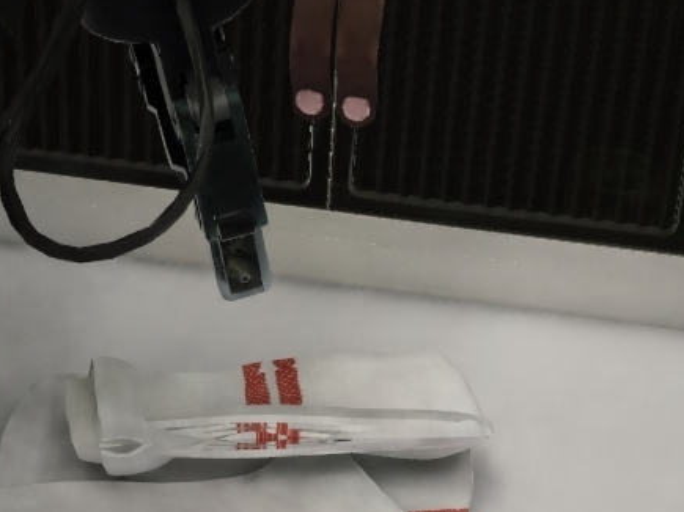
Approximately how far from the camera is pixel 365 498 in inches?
33.50

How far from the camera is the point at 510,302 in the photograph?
1.022 meters

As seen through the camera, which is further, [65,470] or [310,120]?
[310,120]

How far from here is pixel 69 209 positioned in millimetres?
1034

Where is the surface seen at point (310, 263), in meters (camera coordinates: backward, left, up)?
(-1.028, 0.017, -0.004)

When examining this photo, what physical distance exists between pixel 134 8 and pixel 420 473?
0.944ft

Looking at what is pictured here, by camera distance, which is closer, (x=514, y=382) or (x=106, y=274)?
(x=514, y=382)

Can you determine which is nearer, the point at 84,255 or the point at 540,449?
the point at 84,255

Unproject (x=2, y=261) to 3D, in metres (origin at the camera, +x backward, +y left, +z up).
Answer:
(-1.037, 0.186, -0.003)

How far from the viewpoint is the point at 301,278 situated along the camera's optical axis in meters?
1.034

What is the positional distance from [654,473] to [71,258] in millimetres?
396

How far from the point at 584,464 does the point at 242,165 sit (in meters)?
0.287

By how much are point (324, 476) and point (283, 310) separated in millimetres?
165

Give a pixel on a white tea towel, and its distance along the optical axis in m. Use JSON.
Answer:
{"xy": [318, 398], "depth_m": 0.851}

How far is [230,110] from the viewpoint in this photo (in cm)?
69.9

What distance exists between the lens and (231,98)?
0.698m

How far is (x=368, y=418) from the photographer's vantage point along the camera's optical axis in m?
0.840

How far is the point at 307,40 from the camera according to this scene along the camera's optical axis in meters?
0.944
